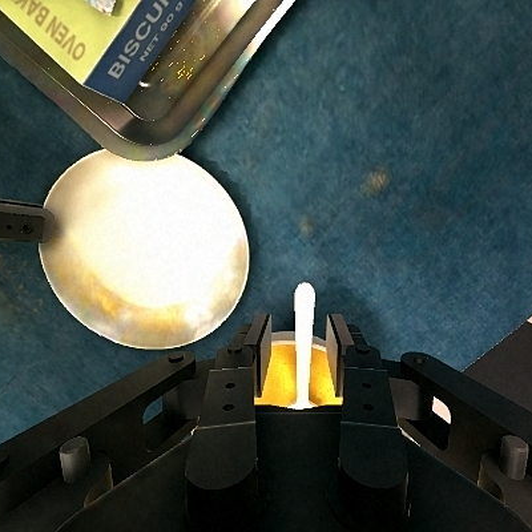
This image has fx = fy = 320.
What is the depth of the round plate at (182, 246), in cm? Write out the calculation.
Real size ≈ 13.9 cm
Edges: (44, 243), (249, 258)
Size in the image = √((249 − 44)² + (258 − 243)²) = 206 px
Distance = focal length × real size / size in the image = 320 × 13.9 / 206 = 21.6 cm
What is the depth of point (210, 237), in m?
0.227
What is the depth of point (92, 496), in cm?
6.7
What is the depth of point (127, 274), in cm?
23.0
